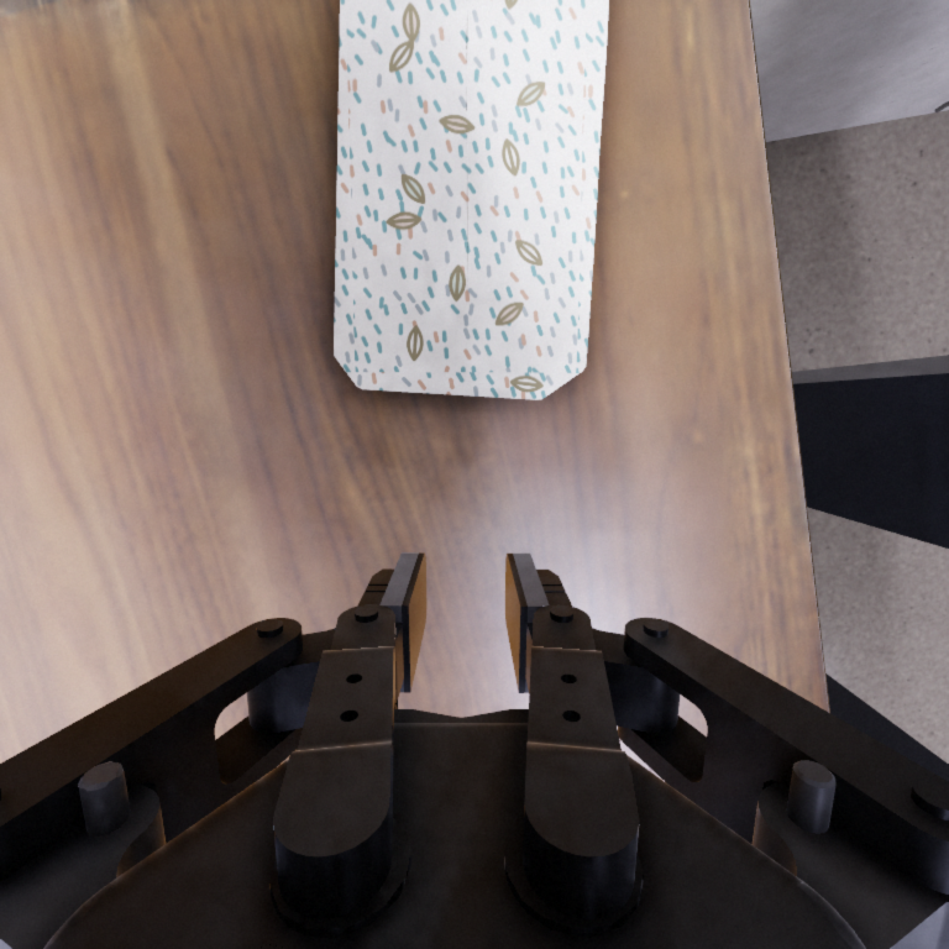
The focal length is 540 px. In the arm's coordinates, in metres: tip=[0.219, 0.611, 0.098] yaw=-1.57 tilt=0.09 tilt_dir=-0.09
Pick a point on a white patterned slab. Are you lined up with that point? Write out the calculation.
White patterned slab: at (462, 315)
Where the gripper would land: (465, 541)
Gap right in the image ≈ -0.001 m
Gap up in the image ≈ 0.085 m
Image right, in the arm's axes = (cos(yaw), sin(yaw)) = (cos(-1.57), sin(-1.57)) = (0.001, -1.000)
Image up, in the arm's axes = (-sin(yaw), cos(yaw)) = (1.000, 0.001)
Move = gap right × image right + gap up × image up = -0.001 × (0.001, -1.000) + 0.085 × (1.000, 0.001) = (0.085, 0.001) m
Goal = tip + move = (0.219, 0.611) + (0.085, 0.001) = (0.304, 0.612) m
Distance to move = √(0.085² + 0.001²) = 0.085 m
Lined up (within 0.02 m)? 0.085 ≥ 0.02, so no
